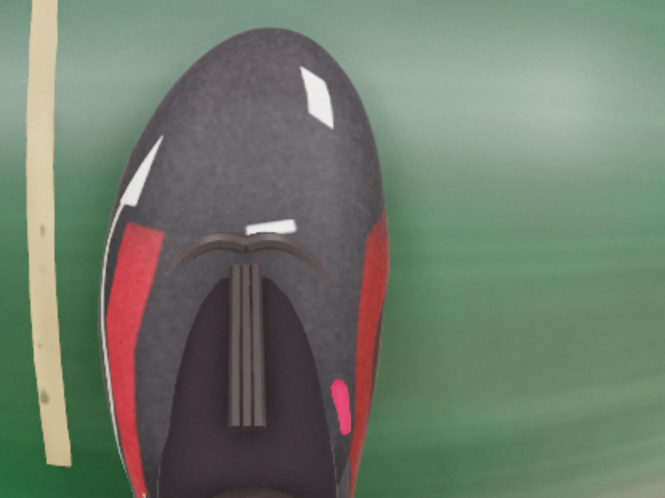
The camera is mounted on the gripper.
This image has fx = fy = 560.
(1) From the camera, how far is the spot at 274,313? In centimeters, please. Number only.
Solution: 14.4
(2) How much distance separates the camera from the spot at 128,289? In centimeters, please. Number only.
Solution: 14.9
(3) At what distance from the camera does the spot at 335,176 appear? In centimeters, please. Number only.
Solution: 15.9
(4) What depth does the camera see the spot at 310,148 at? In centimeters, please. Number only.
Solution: 15.6
